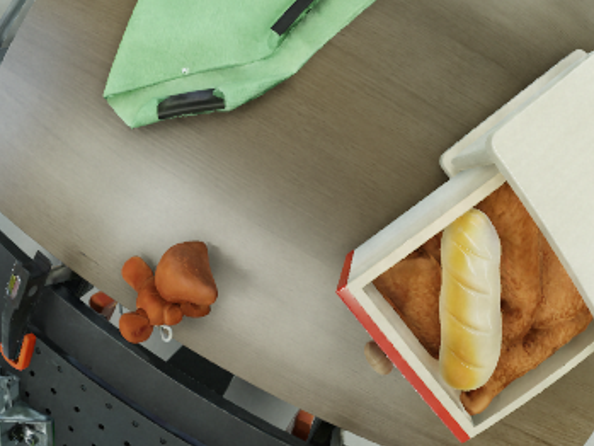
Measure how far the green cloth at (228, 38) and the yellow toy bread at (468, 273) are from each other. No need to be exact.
22 centimeters

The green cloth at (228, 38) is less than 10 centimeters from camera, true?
no

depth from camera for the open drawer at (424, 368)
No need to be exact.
19 centimeters

